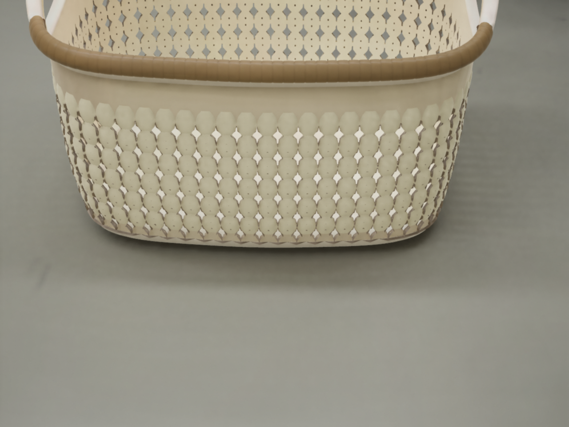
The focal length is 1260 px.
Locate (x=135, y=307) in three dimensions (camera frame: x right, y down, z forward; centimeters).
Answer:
(-9.4, 5.9, 79.9)

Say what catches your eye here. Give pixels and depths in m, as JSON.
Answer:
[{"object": "beige basket", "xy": [402, 135], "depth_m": 0.781}]

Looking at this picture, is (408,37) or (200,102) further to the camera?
(408,37)

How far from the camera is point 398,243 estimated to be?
0.86m

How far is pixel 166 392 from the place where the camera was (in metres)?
0.73

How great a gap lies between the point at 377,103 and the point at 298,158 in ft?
0.56

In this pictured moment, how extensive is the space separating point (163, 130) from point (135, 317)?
4.67 inches

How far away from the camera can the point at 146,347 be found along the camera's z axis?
2.514ft

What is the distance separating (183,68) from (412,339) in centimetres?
21.5

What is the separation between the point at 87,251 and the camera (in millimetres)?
849

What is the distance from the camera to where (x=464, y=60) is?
75.4 centimetres

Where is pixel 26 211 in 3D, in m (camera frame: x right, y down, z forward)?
(-0.182, -0.001, 0.888)

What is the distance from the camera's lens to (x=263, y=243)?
2.738 ft

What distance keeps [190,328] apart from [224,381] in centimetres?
5.4

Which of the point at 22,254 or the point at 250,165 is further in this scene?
the point at 22,254

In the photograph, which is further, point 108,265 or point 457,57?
point 108,265

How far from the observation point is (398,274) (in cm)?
82.8

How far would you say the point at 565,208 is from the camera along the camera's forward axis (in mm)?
891
